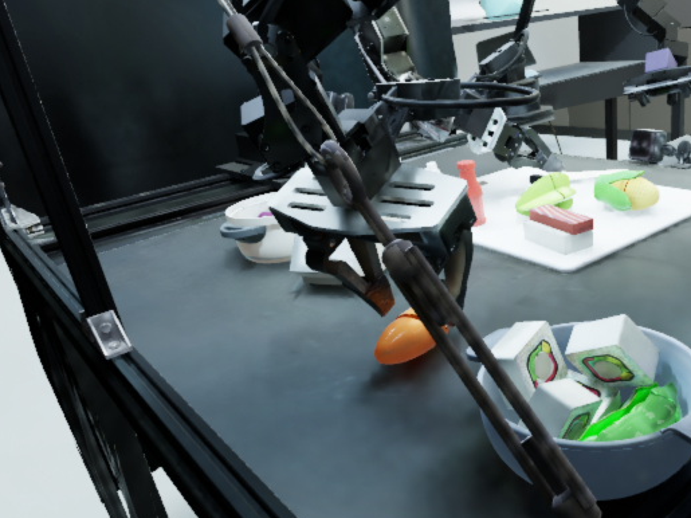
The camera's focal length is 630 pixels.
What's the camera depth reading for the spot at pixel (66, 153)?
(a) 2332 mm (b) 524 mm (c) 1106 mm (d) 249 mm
c
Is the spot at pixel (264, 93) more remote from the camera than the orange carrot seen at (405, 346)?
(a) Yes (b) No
b
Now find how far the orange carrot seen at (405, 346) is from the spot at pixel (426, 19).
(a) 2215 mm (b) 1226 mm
b
